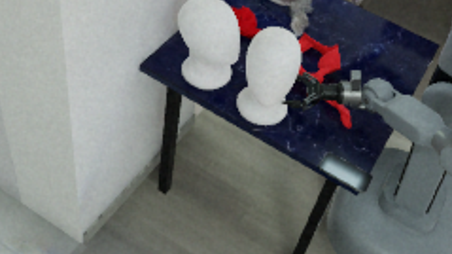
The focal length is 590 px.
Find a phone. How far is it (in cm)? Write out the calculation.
Position in the image: (343, 171)
Opposite edges: (322, 159), (369, 185)
Size in the image = √((369 - 322)² + (185 - 159)²) = 54 px
Actual size ≈ 15.6 cm
Distance from the camera = focal length × actual size / size in the image = 590 × 15.6 / 54 = 170.4 cm
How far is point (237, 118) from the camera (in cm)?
185.5
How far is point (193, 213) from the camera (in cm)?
246.8
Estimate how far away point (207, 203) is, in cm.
250.9
